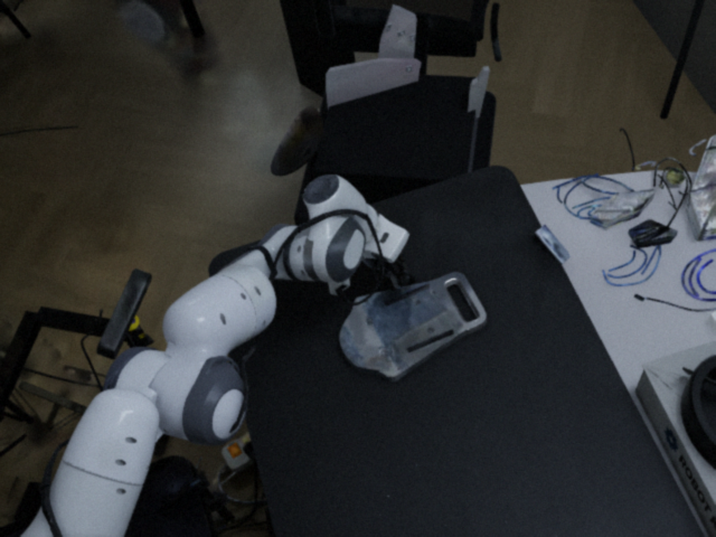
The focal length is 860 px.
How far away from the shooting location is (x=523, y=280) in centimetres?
171.0

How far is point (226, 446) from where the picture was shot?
7.681ft

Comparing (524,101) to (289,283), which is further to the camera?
(524,101)

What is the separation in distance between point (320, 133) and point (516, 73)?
1179 mm

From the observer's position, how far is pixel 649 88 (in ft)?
9.410

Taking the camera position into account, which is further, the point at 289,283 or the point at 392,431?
the point at 289,283

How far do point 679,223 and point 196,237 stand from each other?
1.546 m

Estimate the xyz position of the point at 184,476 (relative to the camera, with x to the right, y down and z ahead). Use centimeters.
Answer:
(-31.9, 38.0, 157.4)

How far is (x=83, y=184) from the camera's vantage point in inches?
115.44

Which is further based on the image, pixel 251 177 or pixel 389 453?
pixel 251 177

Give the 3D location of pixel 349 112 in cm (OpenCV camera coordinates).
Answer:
(-2.1, -39.3, 216.2)

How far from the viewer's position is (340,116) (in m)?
2.158

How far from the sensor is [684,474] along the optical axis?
4.809 feet

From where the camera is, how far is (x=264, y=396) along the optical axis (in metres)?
1.643

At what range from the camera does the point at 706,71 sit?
9.015ft

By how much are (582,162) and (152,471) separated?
1.741 m

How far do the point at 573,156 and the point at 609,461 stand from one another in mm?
1460
